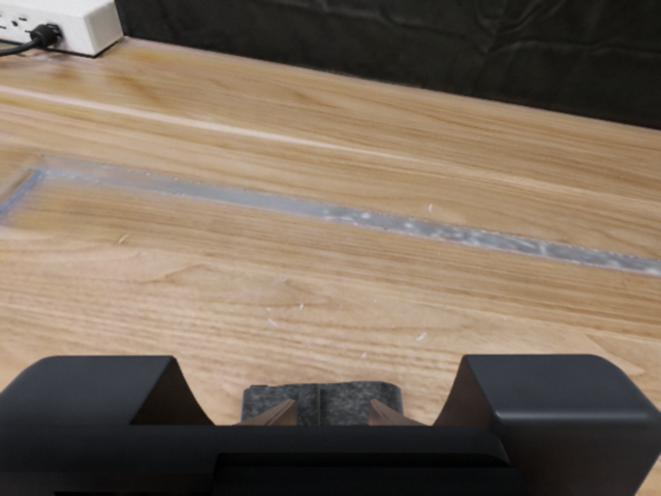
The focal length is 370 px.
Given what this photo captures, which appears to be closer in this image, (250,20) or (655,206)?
(655,206)

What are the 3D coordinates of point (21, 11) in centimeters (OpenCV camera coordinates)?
(-34.6, -26.4, 41.2)

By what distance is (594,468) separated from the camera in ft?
0.14

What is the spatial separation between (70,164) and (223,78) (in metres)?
0.21

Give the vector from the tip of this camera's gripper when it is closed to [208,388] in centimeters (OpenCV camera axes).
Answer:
(-7.0, 1.4, 5.8)

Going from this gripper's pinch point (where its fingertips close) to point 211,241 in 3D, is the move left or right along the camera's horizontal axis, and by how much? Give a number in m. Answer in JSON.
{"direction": "left", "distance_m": 0.091}

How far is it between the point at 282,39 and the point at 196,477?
52.4 centimetres

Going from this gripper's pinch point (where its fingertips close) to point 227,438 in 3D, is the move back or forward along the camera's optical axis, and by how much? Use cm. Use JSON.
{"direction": "back", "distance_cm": 11.5}

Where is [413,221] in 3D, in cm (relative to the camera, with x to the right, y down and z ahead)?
(7.2, -2.3, 32.0)

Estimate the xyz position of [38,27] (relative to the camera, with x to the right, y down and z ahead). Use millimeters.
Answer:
(-327, -247, 413)

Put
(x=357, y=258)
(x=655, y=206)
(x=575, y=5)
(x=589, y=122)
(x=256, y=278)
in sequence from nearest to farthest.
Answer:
(x=256, y=278) → (x=357, y=258) → (x=655, y=206) → (x=575, y=5) → (x=589, y=122)

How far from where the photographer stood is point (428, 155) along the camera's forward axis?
1.276ft

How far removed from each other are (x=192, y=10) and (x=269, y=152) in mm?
261

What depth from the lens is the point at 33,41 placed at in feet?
1.34

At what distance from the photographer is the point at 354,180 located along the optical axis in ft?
1.14

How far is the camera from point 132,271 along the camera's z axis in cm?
25.5

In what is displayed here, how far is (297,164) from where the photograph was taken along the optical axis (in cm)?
35.4

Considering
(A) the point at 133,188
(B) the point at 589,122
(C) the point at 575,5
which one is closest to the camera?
(A) the point at 133,188

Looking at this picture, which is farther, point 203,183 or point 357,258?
point 203,183

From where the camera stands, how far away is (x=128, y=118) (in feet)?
1.22

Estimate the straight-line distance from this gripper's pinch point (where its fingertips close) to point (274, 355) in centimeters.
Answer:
8.2

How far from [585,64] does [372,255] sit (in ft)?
1.30

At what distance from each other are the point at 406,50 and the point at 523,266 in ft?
1.01

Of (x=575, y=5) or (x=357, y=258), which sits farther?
(x=575, y=5)

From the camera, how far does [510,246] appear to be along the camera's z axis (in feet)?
1.03

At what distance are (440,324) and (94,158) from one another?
32.2 cm

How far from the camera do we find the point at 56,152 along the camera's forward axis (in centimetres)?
32.6
